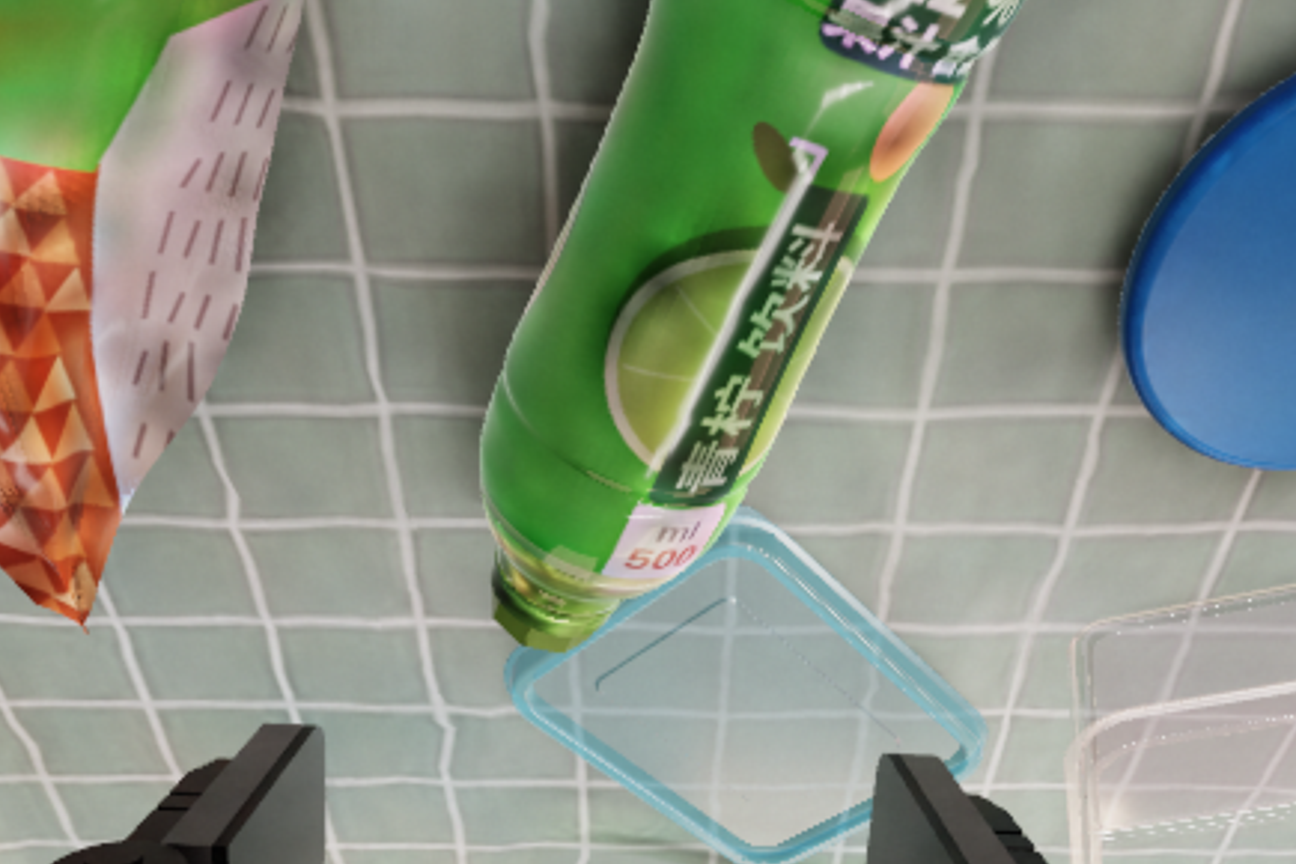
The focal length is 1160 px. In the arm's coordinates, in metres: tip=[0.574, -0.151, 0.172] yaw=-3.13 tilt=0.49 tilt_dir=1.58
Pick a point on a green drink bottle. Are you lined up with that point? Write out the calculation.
Green drink bottle: pixel (695, 242)
Spot straight below the gripper: (619, 369)
Offset right in the picture ≈ 0.013 m
Offset up in the picture ≈ 0.028 m
Picture right, in the arm's axes = (cos(yaw), sin(yaw)) = (cos(-3.13), sin(-3.13)) = (-1.000, -0.012)
Picture up, in the arm's axes = (-sin(yaw), cos(yaw)) = (0.012, -1.000)
Move = offset right × picture right + offset up × picture up = 0.013 × (-1.000, -0.012) + 0.028 × (0.012, -1.000) = (-0.013, -0.028) m
New position = tip + move = (0.574, -0.151) + (-0.013, -0.028) = (0.561, -0.179) m
Length of the move = √((-0.013)² + (-0.028)²) = 0.031 m
Lined up (within 0.02 m)? 0.031 ≥ 0.02, so no
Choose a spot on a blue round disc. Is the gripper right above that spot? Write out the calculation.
Blue round disc: pixel (1261, 210)
Spot straight below the gripper: (619, 369)
Offset right in the picture ≈ 0.141 m
Offset up in the picture ≈ 0.021 m
Picture right, in the arm's axes = (cos(yaw), sin(yaw)) = (cos(-3.13), sin(-3.13)) = (-1.000, -0.012)
Picture up, in the arm's axes = (-sin(yaw), cos(yaw)) = (0.012, -1.000)
Move = offset right × picture right + offset up × picture up = 0.141 × (-1.000, -0.012) + 0.021 × (0.012, -1.000) = (-0.141, -0.023) m
New position = tip + move = (0.574, -0.151) + (-0.141, -0.023) = (0.433, -0.174) m
Length of the move = √((-0.141)² + (-0.023)²) = 0.143 m
Lined up (within 0.02 m)? 0.143 ≥ 0.02, so no
